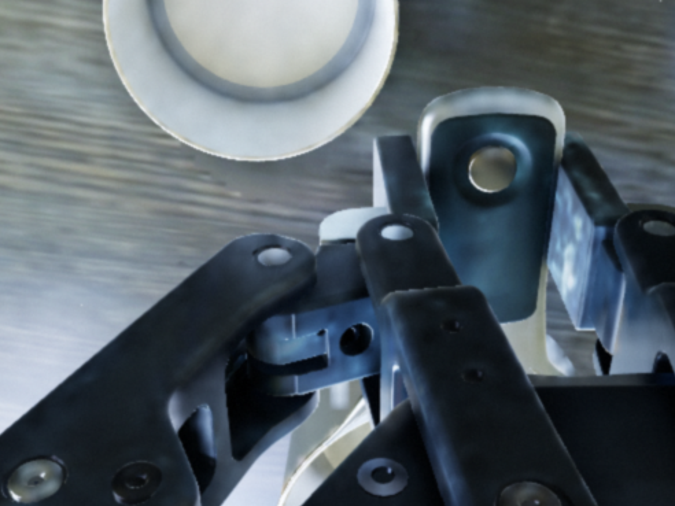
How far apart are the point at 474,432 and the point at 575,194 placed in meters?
0.072

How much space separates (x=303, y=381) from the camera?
0.126 m

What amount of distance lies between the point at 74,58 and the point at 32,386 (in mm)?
126

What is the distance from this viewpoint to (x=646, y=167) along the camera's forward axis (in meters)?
0.266

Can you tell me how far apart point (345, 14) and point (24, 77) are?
97 millimetres

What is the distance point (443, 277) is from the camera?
0.377ft

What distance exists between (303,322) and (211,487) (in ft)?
0.083

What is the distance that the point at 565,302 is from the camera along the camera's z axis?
15.1 centimetres

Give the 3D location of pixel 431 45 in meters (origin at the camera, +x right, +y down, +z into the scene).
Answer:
(0.027, -0.060, 0.246)

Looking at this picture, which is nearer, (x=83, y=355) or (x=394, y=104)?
(x=394, y=104)

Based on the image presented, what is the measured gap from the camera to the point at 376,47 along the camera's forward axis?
0.745 feet

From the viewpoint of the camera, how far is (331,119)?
0.750 feet

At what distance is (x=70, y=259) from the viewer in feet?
0.922

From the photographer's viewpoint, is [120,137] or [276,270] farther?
[120,137]

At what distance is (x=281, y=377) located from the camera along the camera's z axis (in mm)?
125

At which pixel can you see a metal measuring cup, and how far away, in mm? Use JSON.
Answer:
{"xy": [207, 41], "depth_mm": 243}

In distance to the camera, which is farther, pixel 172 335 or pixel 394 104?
pixel 394 104

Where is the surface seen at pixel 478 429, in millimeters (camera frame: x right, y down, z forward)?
(14, 17, 84)
